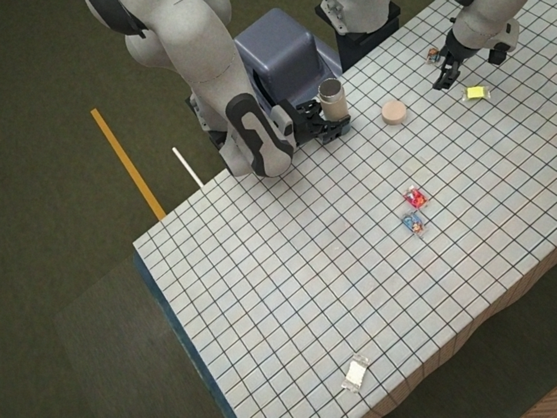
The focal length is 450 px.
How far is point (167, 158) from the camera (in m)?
2.263
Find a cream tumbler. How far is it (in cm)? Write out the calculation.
Pixel: (331, 105)
Edge pixels: (328, 78), (337, 121)
Size in the image = √((337 - 328)² + (121 - 78)²) = 44 px
Real size ≈ 11.0 cm
Distance = focal length · real size / size in the image = 450 · 11.0 / 44 = 112.5 cm
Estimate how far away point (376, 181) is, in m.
1.119
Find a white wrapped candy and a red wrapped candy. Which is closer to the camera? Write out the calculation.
White wrapped candy: pixel (356, 375), depth ≈ 93.8 cm
Red wrapped candy: pixel (415, 196), depth ≈ 106.7 cm
Compare the depths: 93.8 < 106.7
Closer: white wrapped candy
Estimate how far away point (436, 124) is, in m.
1.142
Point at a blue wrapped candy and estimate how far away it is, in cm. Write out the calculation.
Pixel: (416, 226)
Edge pixels: (404, 213), (423, 234)
Size in the image = √((423 - 404)² + (234 - 213)²) = 28 px
Real size ≈ 6.6 cm
Distance = focal length · real size / size in the image = 450 · 6.6 / 28 = 106.1 cm
